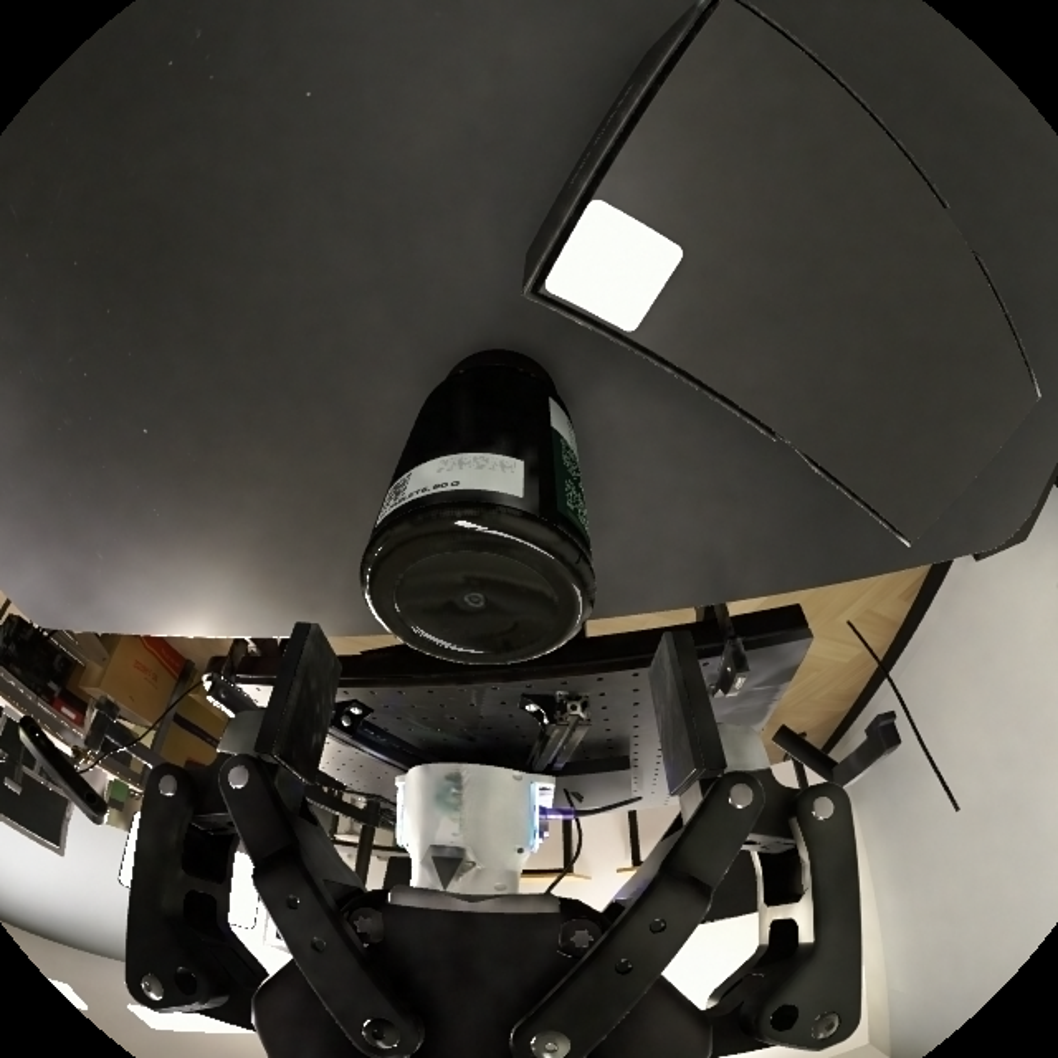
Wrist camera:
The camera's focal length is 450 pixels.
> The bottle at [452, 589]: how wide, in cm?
around 5.8 cm
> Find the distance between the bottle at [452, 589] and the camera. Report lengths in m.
around 0.116 m
